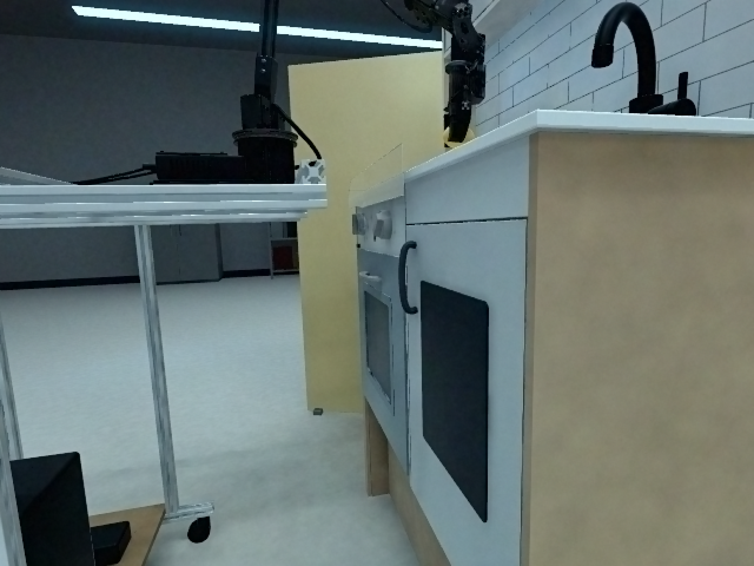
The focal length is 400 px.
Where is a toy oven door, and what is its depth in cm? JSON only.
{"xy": [390, 401], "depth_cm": 66.0}
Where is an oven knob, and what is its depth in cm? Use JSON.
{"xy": [382, 222], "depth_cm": 59.1}
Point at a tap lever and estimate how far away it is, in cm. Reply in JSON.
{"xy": [673, 107], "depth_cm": 40.3}
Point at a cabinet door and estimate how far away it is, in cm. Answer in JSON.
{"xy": [481, 452], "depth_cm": 35.1}
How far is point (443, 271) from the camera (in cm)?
41.5
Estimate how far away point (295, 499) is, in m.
0.93
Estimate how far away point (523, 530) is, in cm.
29.8
